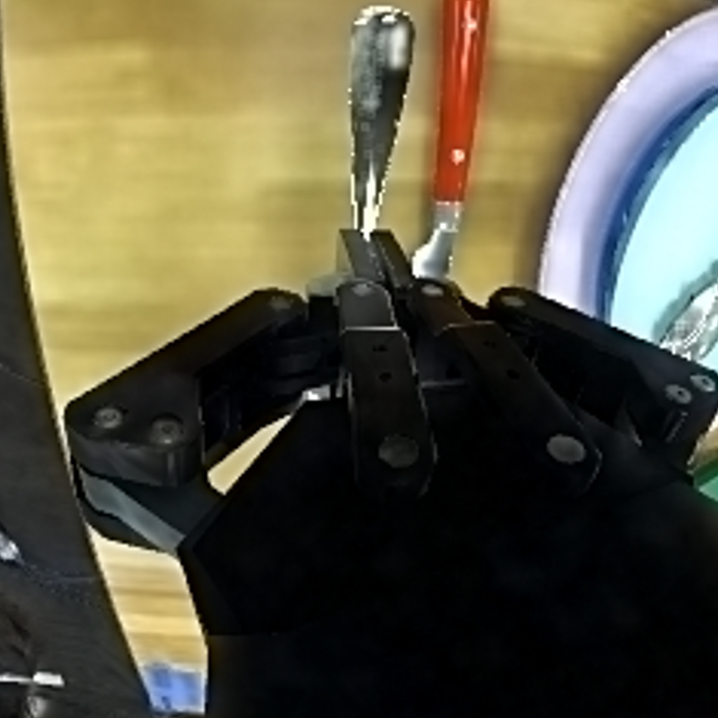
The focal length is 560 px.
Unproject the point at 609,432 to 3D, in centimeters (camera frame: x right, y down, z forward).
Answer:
(4.5, 1.5, 9.6)

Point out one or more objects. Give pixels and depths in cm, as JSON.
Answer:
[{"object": "dark blue plate", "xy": [630, 190], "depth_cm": 21.4}, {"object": "knife", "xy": [456, 111], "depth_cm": 19.4}, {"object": "silver spoon", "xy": [698, 340], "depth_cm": 27.9}, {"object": "silver utensil", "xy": [371, 111], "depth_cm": 14.1}]

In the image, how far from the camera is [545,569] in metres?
0.04

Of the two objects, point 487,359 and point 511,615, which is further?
point 487,359

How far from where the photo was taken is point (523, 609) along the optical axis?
0.04 metres

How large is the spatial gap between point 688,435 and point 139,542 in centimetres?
10.4

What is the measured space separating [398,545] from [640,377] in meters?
0.06

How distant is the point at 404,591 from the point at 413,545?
0.087ft

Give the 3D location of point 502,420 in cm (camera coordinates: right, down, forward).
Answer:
(2.3, 1.0, 8.9)

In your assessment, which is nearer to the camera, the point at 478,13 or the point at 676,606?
the point at 676,606

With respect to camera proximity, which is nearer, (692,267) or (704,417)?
(704,417)

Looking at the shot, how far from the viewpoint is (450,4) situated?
172 mm

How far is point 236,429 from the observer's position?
0.11 metres

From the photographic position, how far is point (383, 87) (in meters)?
0.14

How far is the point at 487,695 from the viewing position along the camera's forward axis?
36mm

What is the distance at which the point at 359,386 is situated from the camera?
0.09 m

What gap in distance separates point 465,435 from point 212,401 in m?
0.05

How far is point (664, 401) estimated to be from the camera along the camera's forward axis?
0.319 feet
